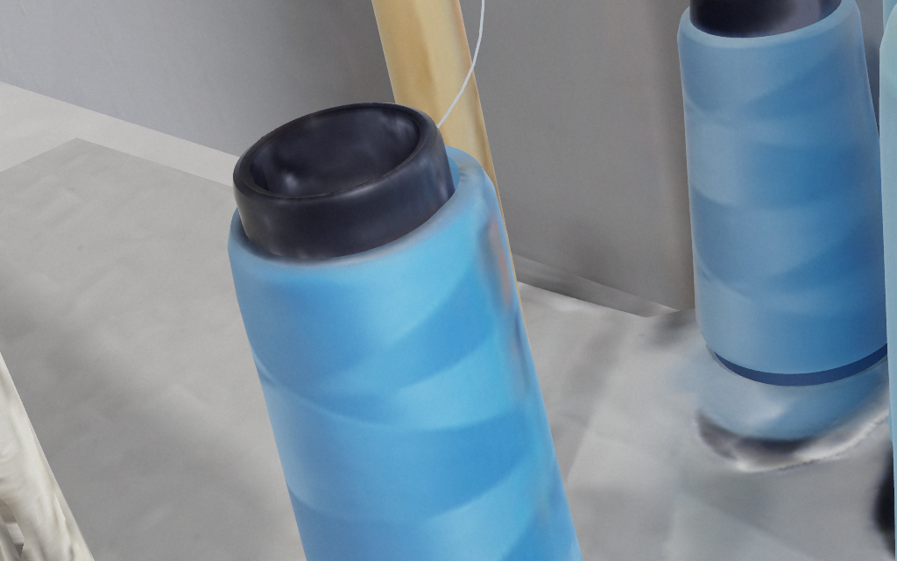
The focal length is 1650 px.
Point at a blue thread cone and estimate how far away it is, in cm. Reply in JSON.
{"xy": [430, 336], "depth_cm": 25.3}
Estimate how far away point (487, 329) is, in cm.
26.0
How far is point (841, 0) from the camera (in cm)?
37.8
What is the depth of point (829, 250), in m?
0.39
